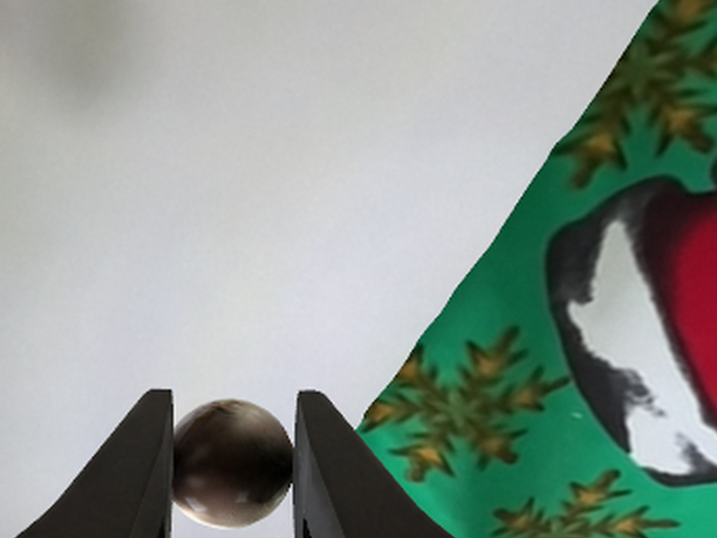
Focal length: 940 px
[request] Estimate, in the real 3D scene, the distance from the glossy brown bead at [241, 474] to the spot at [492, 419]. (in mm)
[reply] 99 millimetres.
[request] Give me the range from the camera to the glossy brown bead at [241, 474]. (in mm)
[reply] 113 millimetres.
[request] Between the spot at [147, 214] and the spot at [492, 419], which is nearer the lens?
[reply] The spot at [147, 214].
